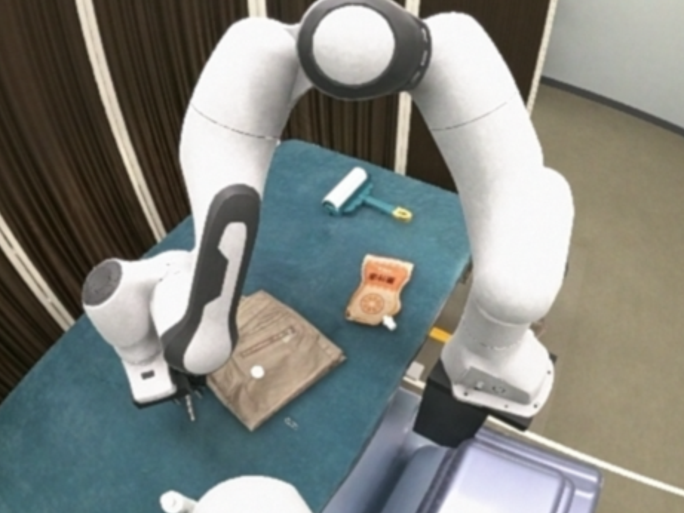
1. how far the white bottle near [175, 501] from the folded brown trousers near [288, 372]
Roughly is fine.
about 0.32 m
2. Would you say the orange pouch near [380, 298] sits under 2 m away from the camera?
yes
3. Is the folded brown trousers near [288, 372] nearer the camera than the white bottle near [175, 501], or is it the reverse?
the white bottle
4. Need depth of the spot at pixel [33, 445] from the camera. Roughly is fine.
about 0.65 m
